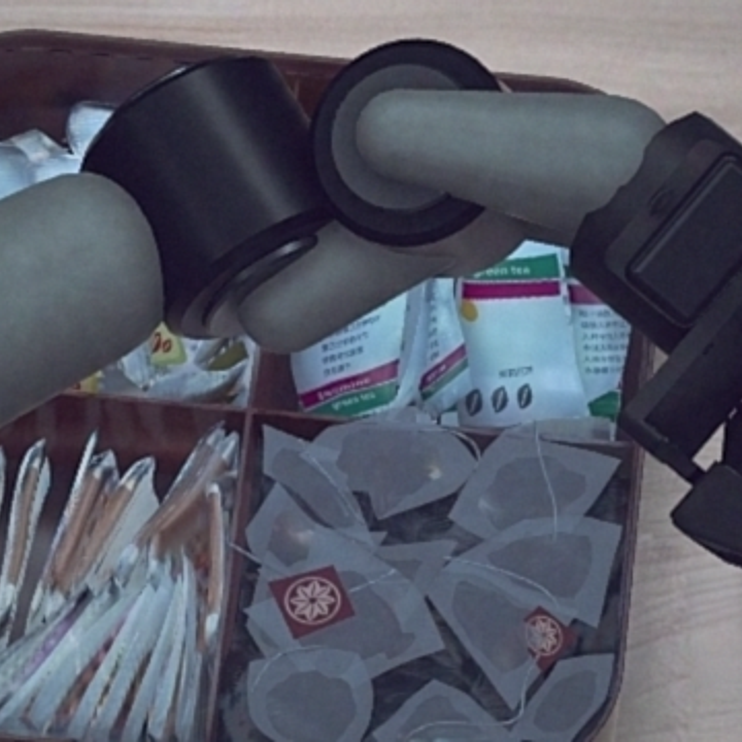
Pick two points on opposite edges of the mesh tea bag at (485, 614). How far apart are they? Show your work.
Physical size ≈ 4.6 cm
Edge pixels: (439, 574), (546, 667)
Size in pixels = √((546 − 439)² + (667 − 574)²) = 142 px
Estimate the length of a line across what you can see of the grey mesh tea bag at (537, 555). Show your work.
Physical size ≈ 2.9 cm
Edge pixels: (522, 599), (552, 517)
Size in pixels = √((552 − 522)² + (599 − 517)²) = 87 px
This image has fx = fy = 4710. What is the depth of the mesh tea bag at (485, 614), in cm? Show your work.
Depth = focal length × physical size / size in pixels = 4710 × 4.6 / 142 = 152.6 cm
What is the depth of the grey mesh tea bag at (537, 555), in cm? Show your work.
Depth = focal length × physical size / size in pixels = 4710 × 2.9 / 87 = 157.0 cm
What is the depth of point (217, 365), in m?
1.544
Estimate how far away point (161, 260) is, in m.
1.285
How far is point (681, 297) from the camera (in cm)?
116.0
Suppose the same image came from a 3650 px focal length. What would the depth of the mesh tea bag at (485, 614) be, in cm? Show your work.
Depth = focal length × physical size / size in pixels = 3650 × 4.6 / 142 = 118.2 cm
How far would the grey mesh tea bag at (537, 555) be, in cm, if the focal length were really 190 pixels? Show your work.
Depth = focal length × physical size / size in pixels = 190 × 2.9 / 87 = 6.3 cm
